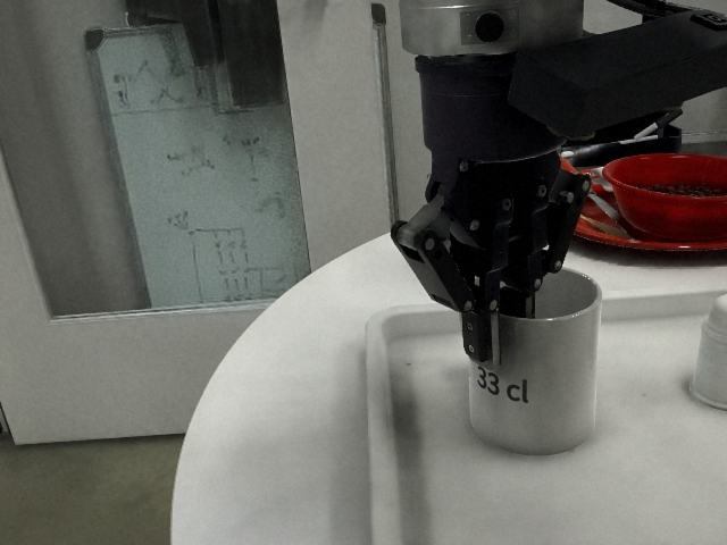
Which is the more faraway one, the utensil at (618, 220) or the point at (30, 446)? Use a full sentence.
Of the utensil at (618, 220) and the point at (30, 446), the more distant from the viewpoint is the point at (30, 446).
Compute the depth of the point at (379, 35) in camera coordinates. In meters, please. Roughly is fine. Use a full sentence.
The range from the camera to the point at (379, 35) is 1.5m.
Which is farther out, the point at (367, 103) or the point at (534, 333)? Use a full sentence.
Of the point at (367, 103) and the point at (534, 333), the camera is farther from the point at (367, 103).
From the camera, how far is the point at (316, 26) (meters)? Roughly is fine. Tell me briefly.
The depth of the point at (316, 26) is 1.4m.
From this vantage point, how far off is the point at (86, 344) (meters)? Roughly is fine. Use a full sentence.
The estimated depth of the point at (86, 344) from the camera is 1.6m.
